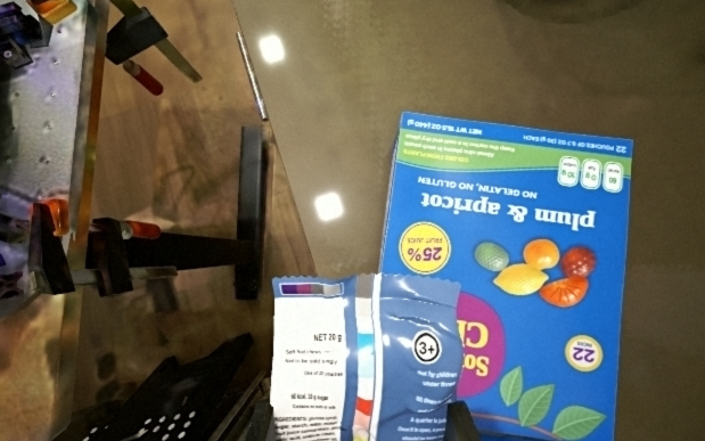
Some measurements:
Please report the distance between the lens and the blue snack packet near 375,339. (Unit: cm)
10.5 centimetres.
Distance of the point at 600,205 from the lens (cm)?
21.2 centimetres.
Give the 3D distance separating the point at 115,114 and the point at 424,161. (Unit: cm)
151.6 centimetres.
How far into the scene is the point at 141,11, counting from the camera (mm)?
418 millimetres.
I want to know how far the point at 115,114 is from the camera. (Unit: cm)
124.9 centimetres.
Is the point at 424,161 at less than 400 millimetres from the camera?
Yes.
